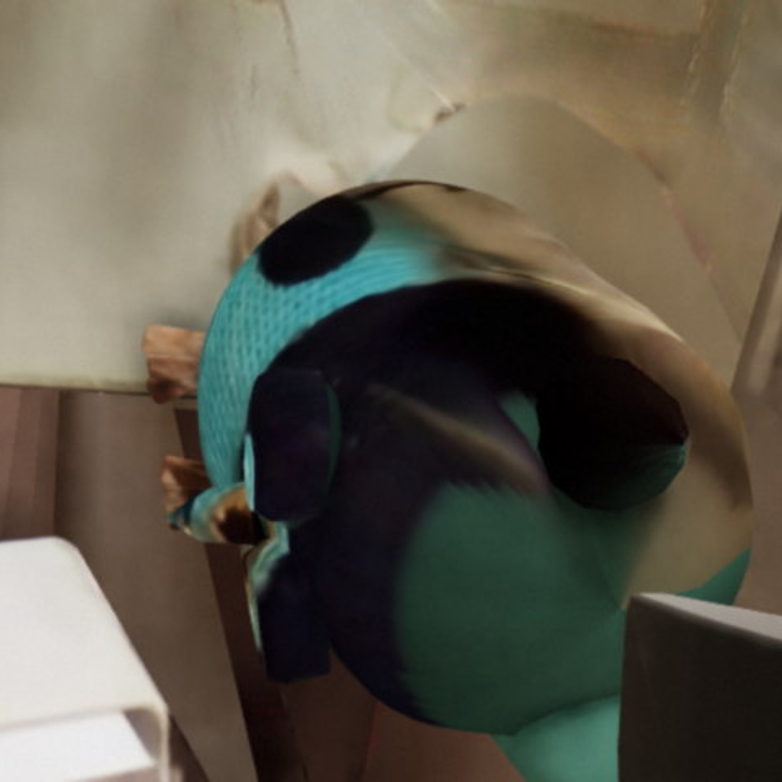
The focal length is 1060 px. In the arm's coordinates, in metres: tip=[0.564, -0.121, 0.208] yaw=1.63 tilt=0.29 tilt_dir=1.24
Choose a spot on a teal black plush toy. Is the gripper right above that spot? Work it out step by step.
Teal black plush toy: pixel (496, 399)
Spot straight below the gripper: (109, 159)
Error right in the picture ≈ 0.061 m
Error up in the picture ≈ -0.024 m
Picture right, in the arm's axes = (cos(yaw), sin(yaw)) = (cos(1.63), sin(1.63)) = (-0.059, 0.998)
Picture up, in the arm's axes = (-sin(yaw), cos(yaw)) = (-0.998, -0.059)
Move = error right * picture right + error up * picture up = 0.061 * (-0.059, 0.998) + (-0.024) * (-0.998, -0.059) = (0.020, 0.062) m
Goal = tip + move = (0.564, -0.121) + (0.020, 0.062) = (0.584, -0.059) m
Distance to move = sqrt(0.020^2 + 0.062^2) = 0.065 m
Lined up (within 0.02 m)? 0.065 >= 0.02, so no
